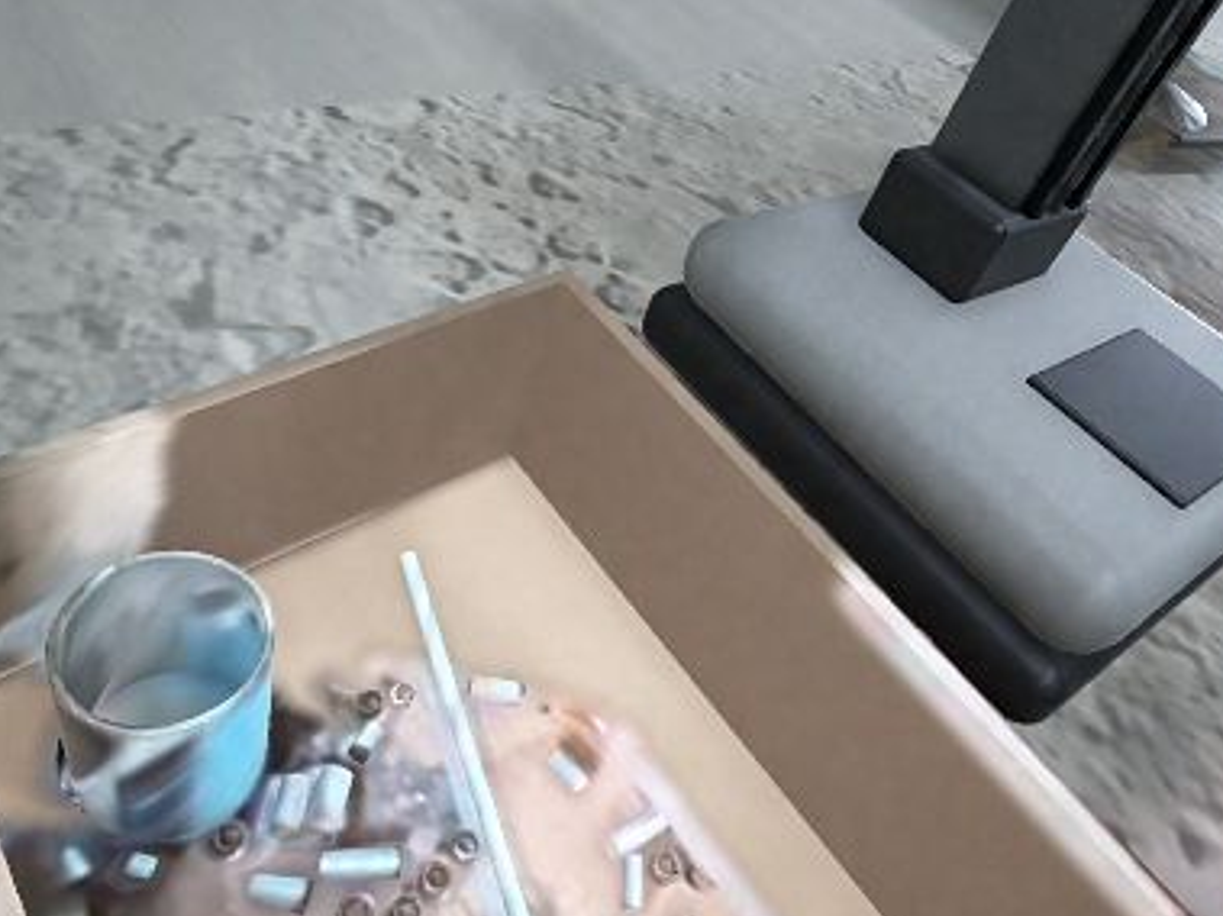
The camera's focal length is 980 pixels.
Say the depth of the blue mug. Use millimeters. Answer in a sentence. -> The blue mug appears at a camera distance of 599mm.
Say the depth of the long silver tube at x=466, y=746. Use millimeters. Answer in a sentence. -> The long silver tube at x=466, y=746 appears at a camera distance of 642mm.
Need the blue mug's length. Use millimeters. Answer in a sentence. -> The estimate for the length of the blue mug is 167mm.
